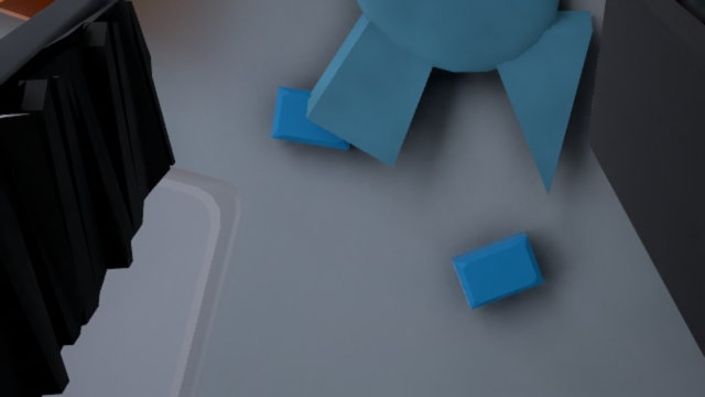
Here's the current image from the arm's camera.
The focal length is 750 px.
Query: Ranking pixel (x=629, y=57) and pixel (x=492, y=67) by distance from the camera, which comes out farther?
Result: Pixel (x=492, y=67)
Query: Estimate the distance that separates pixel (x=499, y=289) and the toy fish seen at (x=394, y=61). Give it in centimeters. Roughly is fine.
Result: 4 cm
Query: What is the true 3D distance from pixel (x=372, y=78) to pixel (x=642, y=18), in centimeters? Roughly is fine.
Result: 7 cm
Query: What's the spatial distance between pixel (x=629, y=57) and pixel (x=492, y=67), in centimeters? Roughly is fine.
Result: 6 cm
